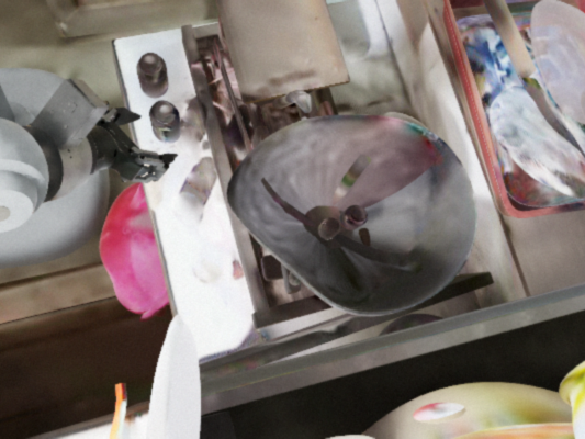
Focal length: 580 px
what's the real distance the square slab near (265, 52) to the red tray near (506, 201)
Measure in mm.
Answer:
roughly 401 millimeters
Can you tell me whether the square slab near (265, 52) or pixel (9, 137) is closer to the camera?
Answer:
pixel (9, 137)
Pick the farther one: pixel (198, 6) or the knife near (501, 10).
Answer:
pixel (198, 6)
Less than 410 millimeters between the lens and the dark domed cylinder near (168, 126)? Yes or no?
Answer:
no
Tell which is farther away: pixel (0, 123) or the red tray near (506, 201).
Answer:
the red tray near (506, 201)
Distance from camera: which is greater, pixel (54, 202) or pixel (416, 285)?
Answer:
pixel (54, 202)
